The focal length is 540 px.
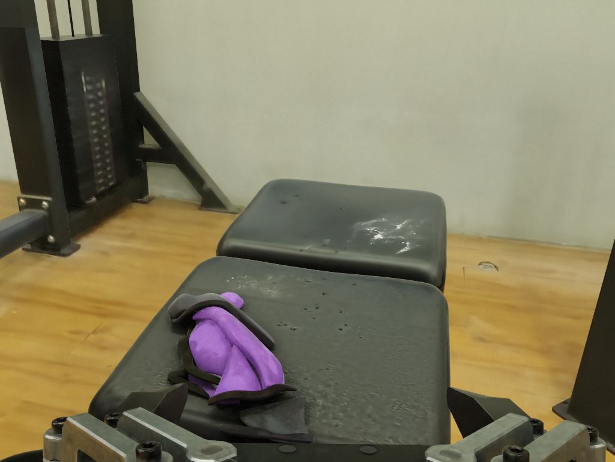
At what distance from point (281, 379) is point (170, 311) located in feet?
0.382

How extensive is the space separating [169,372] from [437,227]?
0.338m

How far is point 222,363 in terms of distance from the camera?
0.361 metres

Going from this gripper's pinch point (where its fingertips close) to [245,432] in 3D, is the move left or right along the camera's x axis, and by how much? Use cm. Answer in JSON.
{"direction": "left", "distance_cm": 4.0}

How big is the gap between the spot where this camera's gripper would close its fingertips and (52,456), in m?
0.113

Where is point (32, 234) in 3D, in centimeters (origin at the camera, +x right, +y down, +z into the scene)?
(-71.1, 1.0, 139.7)

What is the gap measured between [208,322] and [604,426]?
2.709ft

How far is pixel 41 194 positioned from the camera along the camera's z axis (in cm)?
144.0

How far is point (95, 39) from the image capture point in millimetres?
1538

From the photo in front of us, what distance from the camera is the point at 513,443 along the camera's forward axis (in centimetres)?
13.5

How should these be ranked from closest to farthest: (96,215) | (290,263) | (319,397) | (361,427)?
(361,427)
(319,397)
(290,263)
(96,215)

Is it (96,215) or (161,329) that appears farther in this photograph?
(96,215)

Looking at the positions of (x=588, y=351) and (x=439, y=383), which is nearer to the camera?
(x=439, y=383)

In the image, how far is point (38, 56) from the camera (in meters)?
1.326

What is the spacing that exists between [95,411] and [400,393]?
0.200 meters

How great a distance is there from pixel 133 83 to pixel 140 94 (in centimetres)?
4.7

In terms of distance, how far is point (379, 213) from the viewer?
61.4cm

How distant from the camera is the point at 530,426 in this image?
142 millimetres

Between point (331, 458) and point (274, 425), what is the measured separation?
0.679 feet

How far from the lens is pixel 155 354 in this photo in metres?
0.390

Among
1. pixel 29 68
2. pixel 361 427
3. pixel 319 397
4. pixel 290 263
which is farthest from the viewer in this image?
pixel 29 68

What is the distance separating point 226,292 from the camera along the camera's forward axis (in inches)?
18.22

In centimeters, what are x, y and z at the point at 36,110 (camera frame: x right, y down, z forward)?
(-67.5, -29.8, 134.7)

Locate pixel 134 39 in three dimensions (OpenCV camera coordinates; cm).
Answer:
(-55.5, -61.2, 173.2)

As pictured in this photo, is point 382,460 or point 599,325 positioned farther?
point 599,325

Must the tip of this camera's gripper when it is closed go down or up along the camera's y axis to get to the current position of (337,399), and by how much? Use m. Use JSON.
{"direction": "down", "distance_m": 0.046}

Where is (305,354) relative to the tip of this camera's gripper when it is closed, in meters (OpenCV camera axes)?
(-0.005, 0.025, 0.162)
